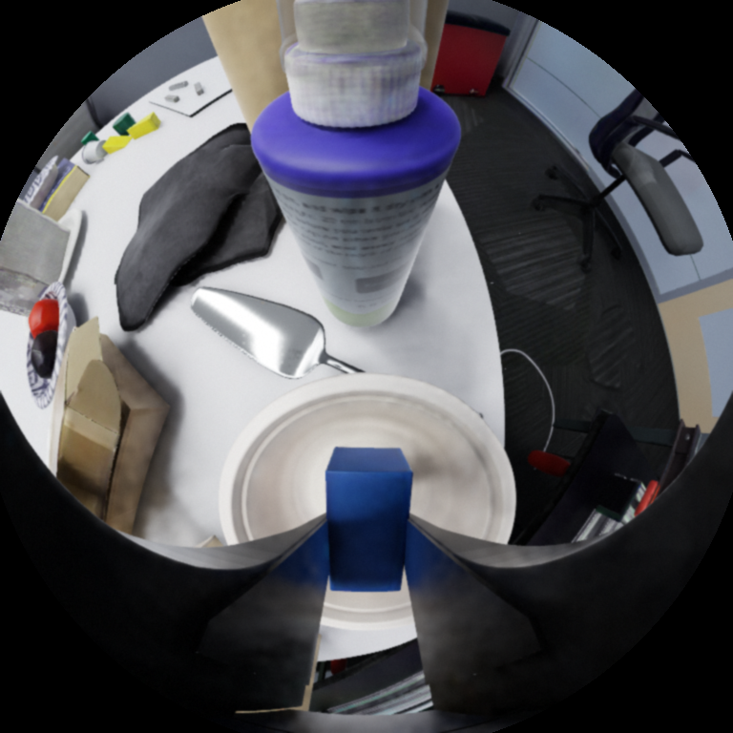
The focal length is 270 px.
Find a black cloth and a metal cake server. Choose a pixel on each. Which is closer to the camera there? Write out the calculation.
Black cloth: at (200, 198), depth ≈ 15.1 cm
Metal cake server: at (277, 343), depth ≈ 17.2 cm
Comparison: 15.1 < 17.2
Closer: black cloth
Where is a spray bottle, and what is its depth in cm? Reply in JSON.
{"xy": [369, 226], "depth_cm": 5.9}
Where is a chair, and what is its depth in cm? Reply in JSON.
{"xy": [588, 210], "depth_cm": 85.2}
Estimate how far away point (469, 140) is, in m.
1.015
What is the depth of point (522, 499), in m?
0.875
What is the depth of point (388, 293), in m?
0.117
